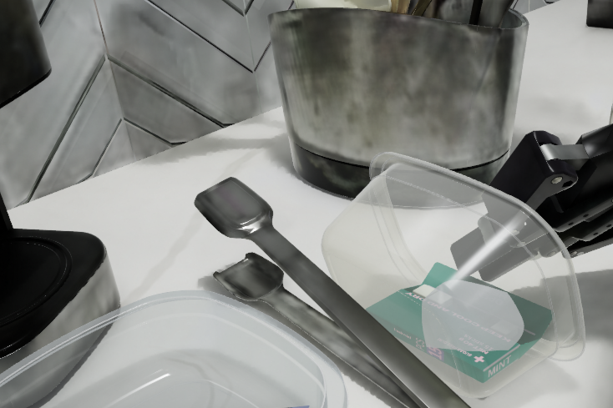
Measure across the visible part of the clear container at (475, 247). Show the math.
Real span ≈ 14.8 cm
Opposite edges: (367, 184), (559, 361)
Span in the image = sqrt((559 - 367)^2 + (361 - 184)^2) = 261 px
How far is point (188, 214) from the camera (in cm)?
63.2
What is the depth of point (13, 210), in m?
0.669
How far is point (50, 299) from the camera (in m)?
0.454
